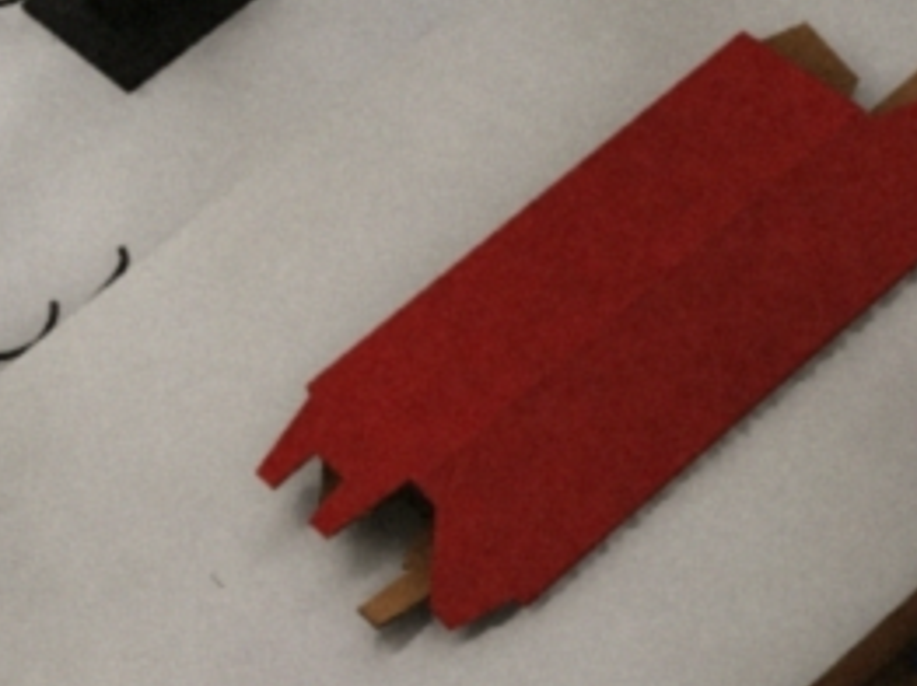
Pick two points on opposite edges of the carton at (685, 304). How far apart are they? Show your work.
Real size ≈ 12.8 cm
Endpoints: (571, 172), (765, 398)
Apparent size = √((765 − 571)² + (398 − 172)²) = 298 px
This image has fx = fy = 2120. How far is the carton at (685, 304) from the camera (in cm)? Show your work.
Distance = focal length × real size ÷ apparent size = 2120 × 12.8 ÷ 298 = 91.1 cm
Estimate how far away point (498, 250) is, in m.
0.874
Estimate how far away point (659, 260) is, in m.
0.858
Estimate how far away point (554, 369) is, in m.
0.839
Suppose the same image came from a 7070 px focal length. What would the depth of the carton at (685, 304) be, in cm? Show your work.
Distance = focal length × real size ÷ apparent size = 7070 × 12.8 ÷ 298 = 303.7 cm
